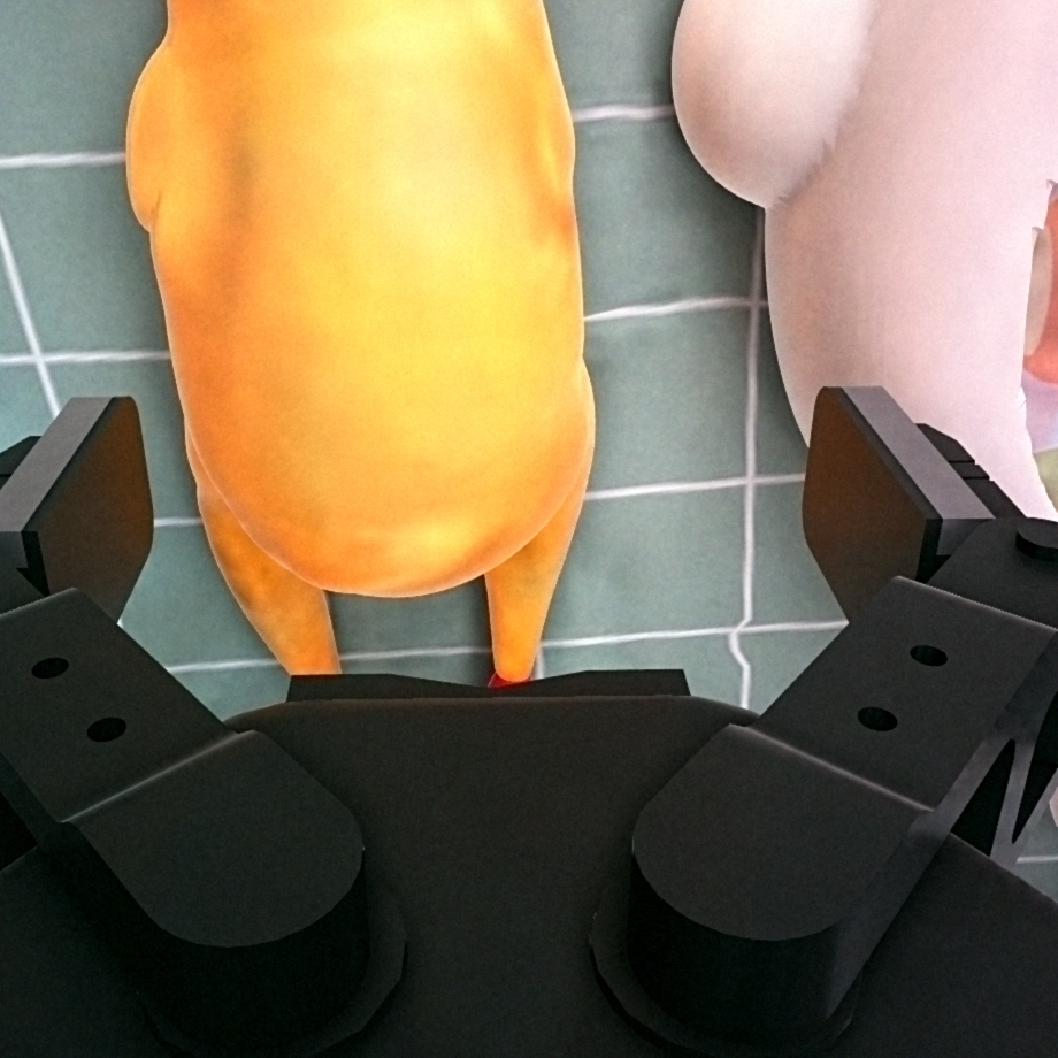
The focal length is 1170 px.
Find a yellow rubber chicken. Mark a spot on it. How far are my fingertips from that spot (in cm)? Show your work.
Where the fingertips would meet: pixel (477, 440), depth ≈ 15.5 cm
Yellow rubber chicken: pixel (382, 384), depth ≈ 16.8 cm
Ahead = object depth − fingertip depth = 16.8 − 15.5 = 1.3 cm
Right of the fingertips ≈ -1.3 cm
Down from the fingertips ≈ -0.8 cm
Distance = √(ahead² + right² + down²) = √(1.3² + (-1.3)² + (-0.8)²) = 2.0 cm
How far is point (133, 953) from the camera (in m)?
0.063
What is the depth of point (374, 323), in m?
0.166
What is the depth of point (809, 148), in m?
0.191
